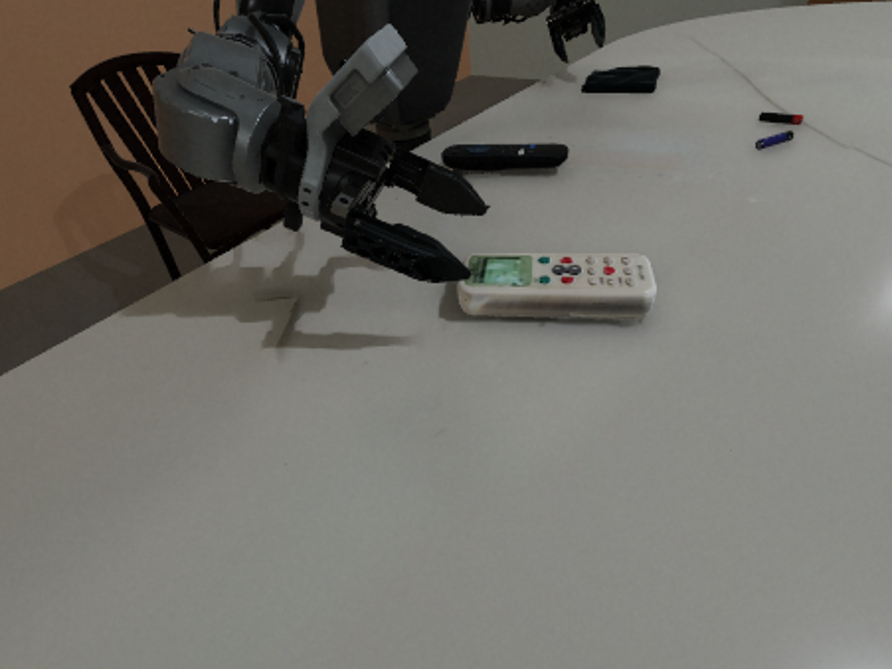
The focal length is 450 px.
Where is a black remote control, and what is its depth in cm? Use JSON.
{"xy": [552, 153], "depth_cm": 48.3}
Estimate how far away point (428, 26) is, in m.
0.558
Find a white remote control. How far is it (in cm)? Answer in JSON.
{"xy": [590, 274], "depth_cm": 30.9}
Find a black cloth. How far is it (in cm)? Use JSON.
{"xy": [641, 78], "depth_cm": 68.7}
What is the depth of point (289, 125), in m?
0.252
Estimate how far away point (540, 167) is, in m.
0.489
